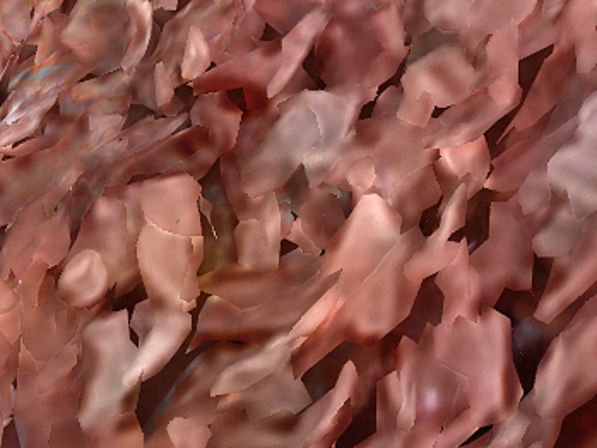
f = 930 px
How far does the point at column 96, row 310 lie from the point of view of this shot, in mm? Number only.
166

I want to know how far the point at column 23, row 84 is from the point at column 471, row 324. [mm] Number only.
131

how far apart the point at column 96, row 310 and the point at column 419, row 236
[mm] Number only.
60

